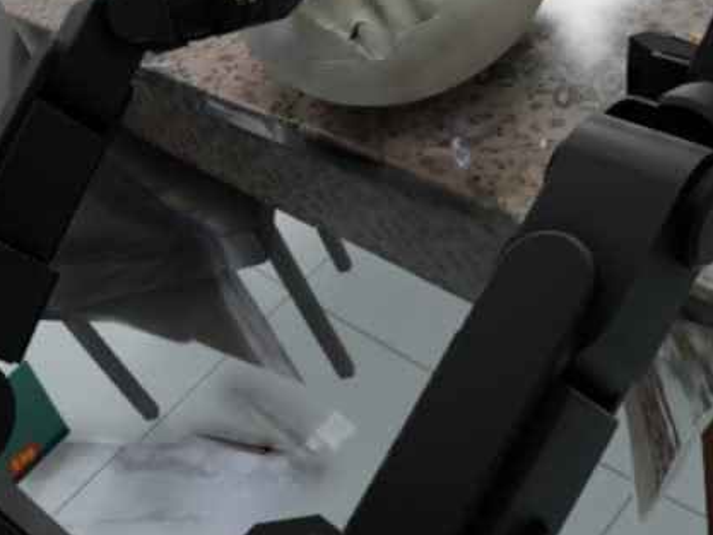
Prompt: If you measured from the camera, would point <216, 264> or point <633, 175> be closer?
Response: Point <633, 175>.

Prompt: what is distance between point <101, 320> and point <544, 96>
Response: About 76.6 cm.

Prompt: Which object lies further away from the lens, point <660, 407> or point <544, 96>?
Response: Point <544, 96>.

Prompt: What distance separates point <349, 182> from the camera?
Response: About 83.2 cm.

